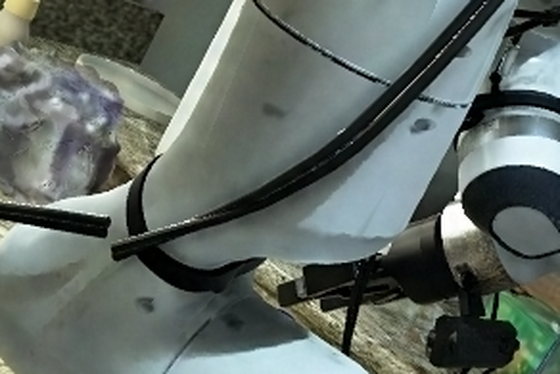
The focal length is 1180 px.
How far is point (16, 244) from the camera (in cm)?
58.0
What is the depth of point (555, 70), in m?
0.92
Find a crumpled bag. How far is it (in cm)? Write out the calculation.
Pixel: (35, 140)
Edge pixels: (7, 193), (43, 49)
Size in the image = sqrt((43 - 7)**2 + (193 - 49)**2) = 148 px
True size ~ 20.0 cm
Distance = focal length * true size / size in the image = 1180 * 20.0 / 148 = 159.5 cm
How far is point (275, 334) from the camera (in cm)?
56.9
